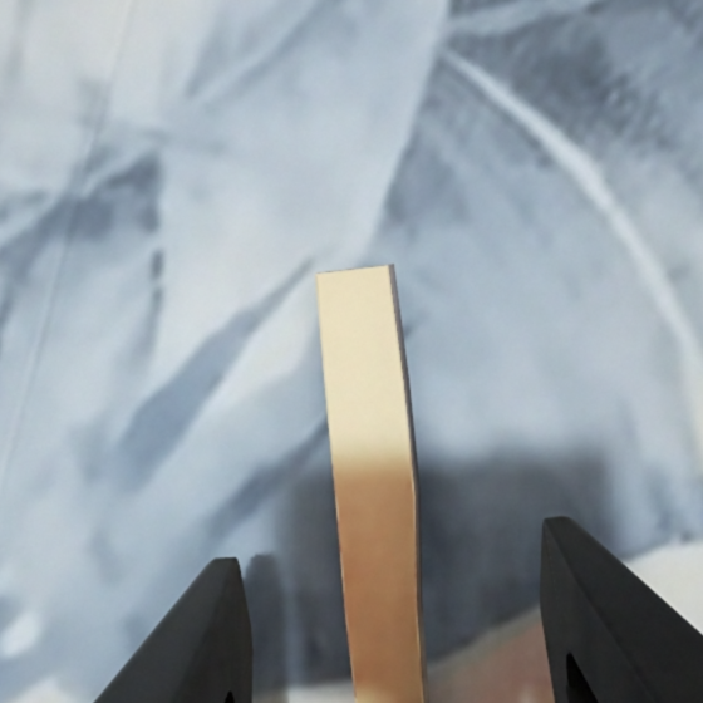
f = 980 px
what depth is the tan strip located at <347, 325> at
13.0 cm

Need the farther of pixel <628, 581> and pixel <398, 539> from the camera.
Pixel <398, 539>

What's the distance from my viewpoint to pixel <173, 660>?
8.6 cm

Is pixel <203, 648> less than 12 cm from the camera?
Yes

